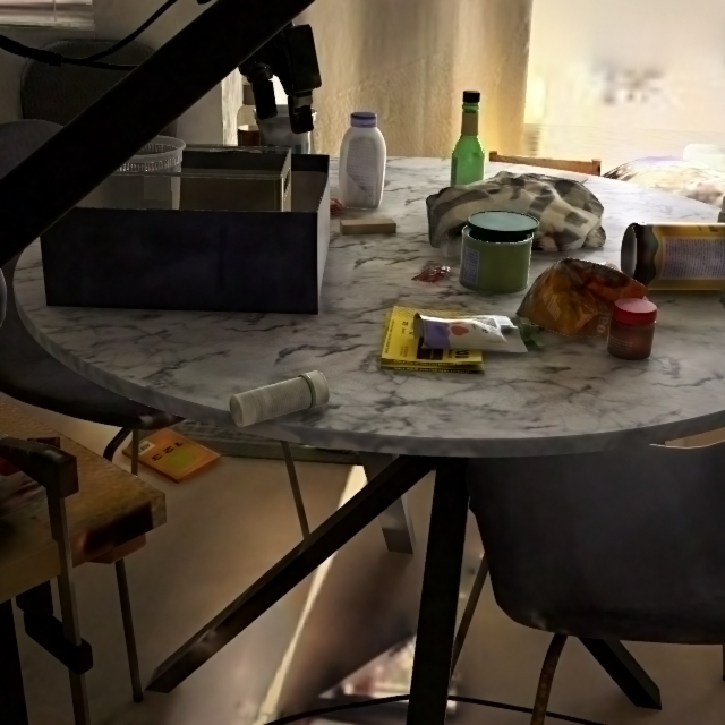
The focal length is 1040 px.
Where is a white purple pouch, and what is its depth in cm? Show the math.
Position in the image: (441, 327)
Opposite edges: (413, 331), (520, 334)
Size in pixels = √((520 − 413)² + (334 − 331)²) = 107 px
Real size ≈ 11.3 cm
Distance from the camera = focal length × real size ÷ size in pixels = 1040 × 11.3 ÷ 107 = 109.8 cm
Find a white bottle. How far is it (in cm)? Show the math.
Position in the image: (356, 144)
Opposite edges: (360, 208), (364, 128)
Size in pixels = √((364 − 360)² + (208 − 128)²) = 80 px
Real size ≈ 11.7 cm
Distance from the camera = focal length × real size ÷ size in pixels = 1040 × 11.7 ÷ 80 = 152.1 cm
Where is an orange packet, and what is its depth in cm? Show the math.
Position in the image: (553, 306)
Opposite edges: (558, 332), (608, 262)
Size in pixels = √((608 − 558)² + (332 − 262)²) = 86 px
Real size ≈ 9.0 cm
Distance from the camera = focal length × real size ÷ size in pixels = 1040 × 9.0 ÷ 86 = 108.8 cm
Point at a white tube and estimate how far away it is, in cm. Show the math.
Position in the image: (287, 394)
Opposite edges: (231, 414), (314, 389)
Size in pixels = √((314 − 231)² + (414 − 389)²) = 87 px
Real size ≈ 7.8 cm
Distance from the camera = focal length × real size ÷ size in pixels = 1040 × 7.8 ÷ 87 = 93.2 cm
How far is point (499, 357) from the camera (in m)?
1.066
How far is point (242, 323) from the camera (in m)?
1.132
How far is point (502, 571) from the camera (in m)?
1.225
